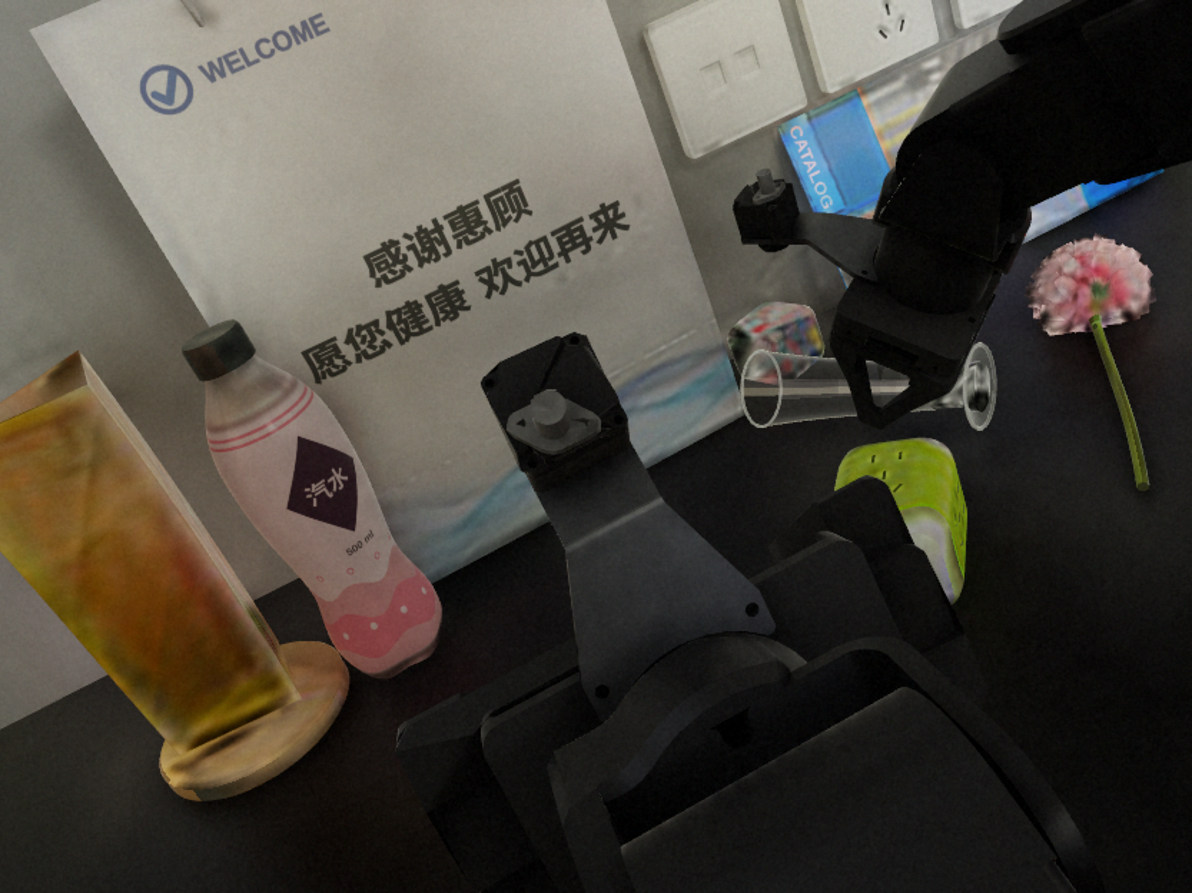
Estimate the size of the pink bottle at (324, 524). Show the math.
Actual span: about 18.3 cm
Endpoints: (232, 370), (409, 665)
Span in the image = sqrt((409 - 232)^2 + (665 - 370)^2) = 344 px
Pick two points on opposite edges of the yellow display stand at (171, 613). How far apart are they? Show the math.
Actual span: about 22.7 cm
Endpoints: (4, 399), (290, 766)
Span in the image = sqrt((290 - 4)^2 + (766 - 399)^2) = 465 px
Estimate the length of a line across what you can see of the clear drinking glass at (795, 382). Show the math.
Actual span: about 3.9 cm
Endpoints: (792, 355), (800, 420)
Span in the image = sqrt((800 - 792)^2 + (420 - 355)^2) = 65 px
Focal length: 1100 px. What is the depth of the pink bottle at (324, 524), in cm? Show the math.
Distance from the camera = focal length * actual span / span in the image = 1100 * 18.3 / 344 = 58.5 cm
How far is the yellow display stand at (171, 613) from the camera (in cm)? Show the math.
Distance from the camera = focal length * actual span / span in the image = 1100 * 22.7 / 465 = 53.7 cm
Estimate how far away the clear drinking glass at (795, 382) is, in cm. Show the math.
Distance from the camera = focal length * actual span / span in the image = 1100 * 3.9 / 65 = 66.0 cm
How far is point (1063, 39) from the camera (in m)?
0.416
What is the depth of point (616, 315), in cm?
63.9
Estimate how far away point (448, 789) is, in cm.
27.2
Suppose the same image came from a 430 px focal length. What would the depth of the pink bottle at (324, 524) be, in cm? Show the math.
Distance from the camera = focal length * actual span / span in the image = 430 * 18.3 / 344 = 22.9 cm
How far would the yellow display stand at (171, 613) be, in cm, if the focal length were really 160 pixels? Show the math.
Distance from the camera = focal length * actual span / span in the image = 160 * 22.7 / 465 = 7.8 cm
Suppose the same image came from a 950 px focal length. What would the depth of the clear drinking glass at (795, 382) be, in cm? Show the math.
Distance from the camera = focal length * actual span / span in the image = 950 * 3.9 / 65 = 57.0 cm
